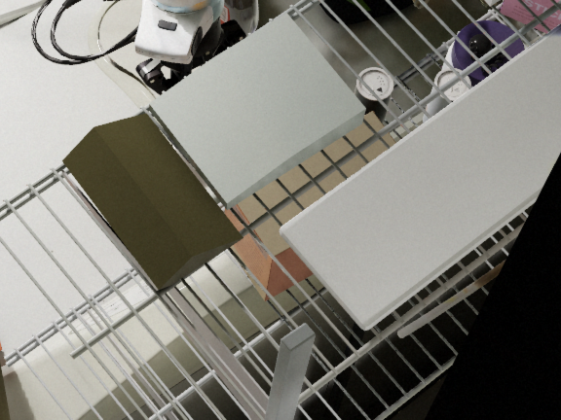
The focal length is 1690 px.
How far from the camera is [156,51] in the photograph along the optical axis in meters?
1.83

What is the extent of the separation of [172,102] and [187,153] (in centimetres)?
5.0

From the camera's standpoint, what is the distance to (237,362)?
1456mm

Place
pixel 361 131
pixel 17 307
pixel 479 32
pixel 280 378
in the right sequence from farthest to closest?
pixel 17 307, pixel 479 32, pixel 361 131, pixel 280 378

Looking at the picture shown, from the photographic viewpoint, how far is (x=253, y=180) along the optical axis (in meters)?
1.49

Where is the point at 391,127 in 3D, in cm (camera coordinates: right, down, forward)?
(10.1, -7.6, 155.4)

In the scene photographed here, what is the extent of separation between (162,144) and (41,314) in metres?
0.72

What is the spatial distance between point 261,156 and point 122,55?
0.86m

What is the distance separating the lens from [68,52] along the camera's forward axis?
2.34 m

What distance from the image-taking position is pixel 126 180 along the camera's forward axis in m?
1.47

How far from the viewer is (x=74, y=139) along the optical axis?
7.498 ft

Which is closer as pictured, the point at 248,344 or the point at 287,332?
the point at 248,344

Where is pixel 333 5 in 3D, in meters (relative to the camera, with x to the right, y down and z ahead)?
(0.075, -0.289, 2.386)

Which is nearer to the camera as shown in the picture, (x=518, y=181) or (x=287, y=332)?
(x=518, y=181)

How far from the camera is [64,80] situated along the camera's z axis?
7.612 ft

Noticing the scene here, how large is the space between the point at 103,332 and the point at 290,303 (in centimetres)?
76.5

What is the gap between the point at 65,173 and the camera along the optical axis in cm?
151.4
